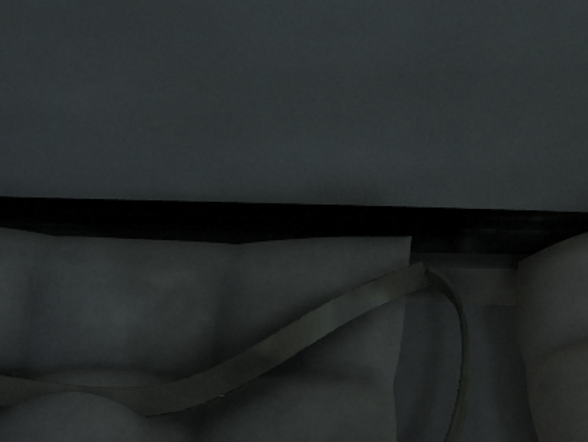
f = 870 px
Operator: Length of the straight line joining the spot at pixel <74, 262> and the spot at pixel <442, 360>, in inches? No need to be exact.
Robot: 6 inches.
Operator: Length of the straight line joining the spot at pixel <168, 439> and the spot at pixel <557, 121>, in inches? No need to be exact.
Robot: 7 inches.
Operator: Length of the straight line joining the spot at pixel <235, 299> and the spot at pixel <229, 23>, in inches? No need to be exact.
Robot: 4 inches.
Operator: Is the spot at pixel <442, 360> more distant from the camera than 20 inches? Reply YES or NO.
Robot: NO.
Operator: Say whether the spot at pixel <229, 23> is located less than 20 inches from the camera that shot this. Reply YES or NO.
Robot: YES.
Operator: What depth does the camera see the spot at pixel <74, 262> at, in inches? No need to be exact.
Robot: 13 inches.
